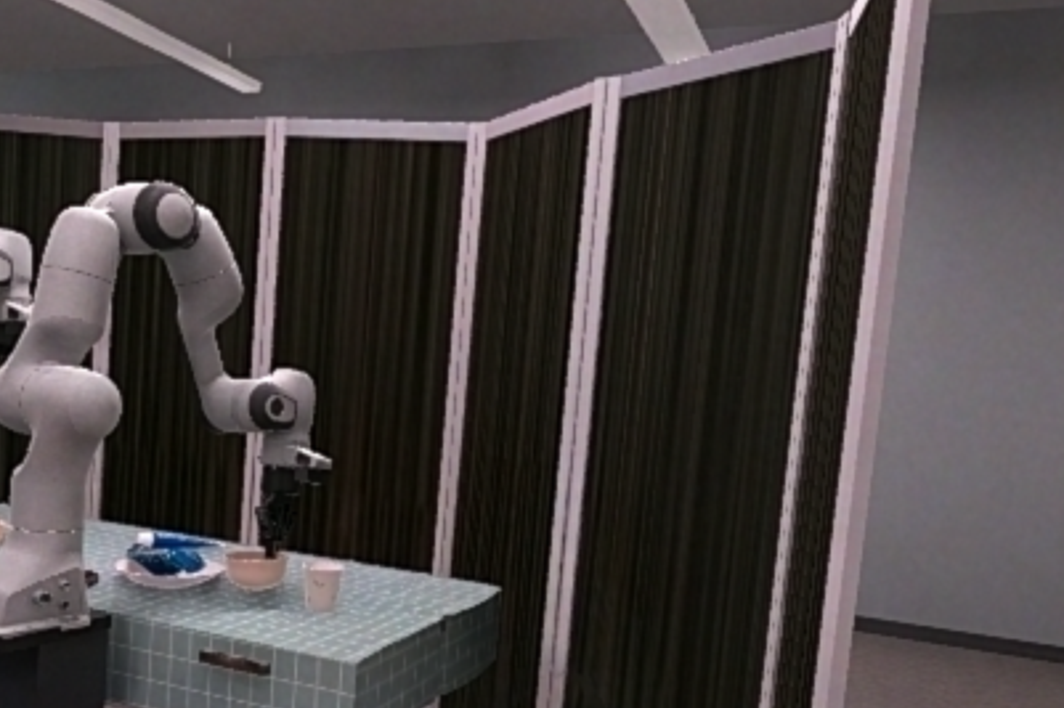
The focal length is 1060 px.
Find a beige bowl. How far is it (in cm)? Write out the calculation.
Pixel: (250, 574)
Edges: (225, 570), (286, 570)
Size in pixels = 286 - 225 = 61 px
Actual size: about 10.8 cm
Distance = focal length * actual size / size in pixels = 1060 * 10.8 / 61 = 187.7 cm
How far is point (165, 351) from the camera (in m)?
2.999
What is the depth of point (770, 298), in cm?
188.2
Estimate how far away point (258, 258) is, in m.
2.848
